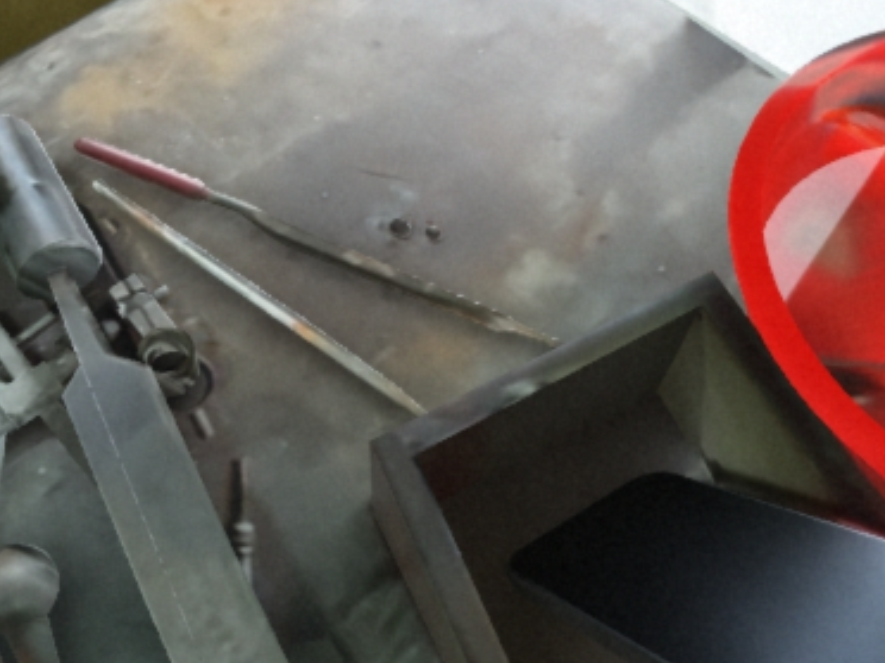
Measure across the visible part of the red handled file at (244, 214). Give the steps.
Actual size ≈ 18.2 cm
Edges: (76, 140), (519, 335)
Apparent size = √((519 − 76)² + (335 − 140)²) = 484 px
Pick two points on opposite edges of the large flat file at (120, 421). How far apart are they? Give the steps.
Actual size ≈ 2.8 cm
Edges: (81, 439), (166, 400)
Apparent size = √((166 − 81)² + (439 − 400)²) = 94 px
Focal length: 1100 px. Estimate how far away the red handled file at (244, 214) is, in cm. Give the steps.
Depth = focal length × actual size / apparent size = 1100 × 18.2 / 484 = 41.4 cm
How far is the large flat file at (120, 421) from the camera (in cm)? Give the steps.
Depth = focal length × actual size / apparent size = 1100 × 2.8 / 94 = 32.8 cm
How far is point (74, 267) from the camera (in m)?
0.38
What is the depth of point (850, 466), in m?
0.28
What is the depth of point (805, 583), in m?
0.25
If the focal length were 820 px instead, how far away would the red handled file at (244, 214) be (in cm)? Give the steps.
Depth = focal length × actual size / apparent size = 820 × 18.2 / 484 = 30.8 cm
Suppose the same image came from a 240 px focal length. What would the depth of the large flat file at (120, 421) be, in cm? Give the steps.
Depth = focal length × actual size / apparent size = 240 × 2.8 / 94 = 7.1 cm
